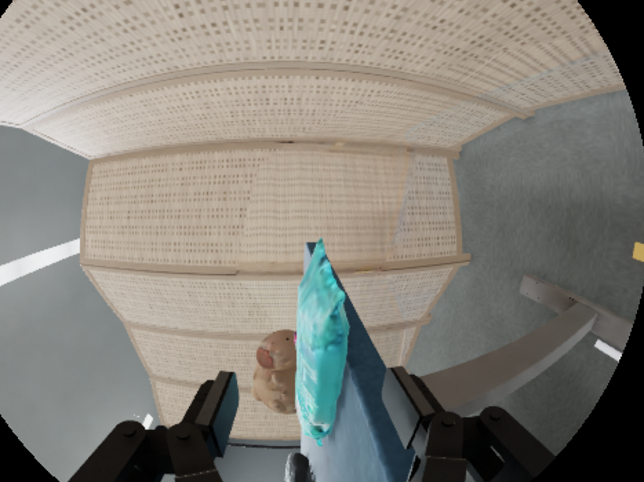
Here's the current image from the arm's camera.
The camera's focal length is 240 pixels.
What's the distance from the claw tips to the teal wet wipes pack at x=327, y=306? Estimated at 5.9 cm.
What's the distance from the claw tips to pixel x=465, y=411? Estimated at 31.5 cm.
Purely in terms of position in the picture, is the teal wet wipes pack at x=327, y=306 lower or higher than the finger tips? In the picture, the teal wet wipes pack at x=327, y=306 appears higher than the finger tips.
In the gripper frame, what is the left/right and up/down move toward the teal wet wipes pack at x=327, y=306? Go 1.3 cm right and 2.1 cm up.
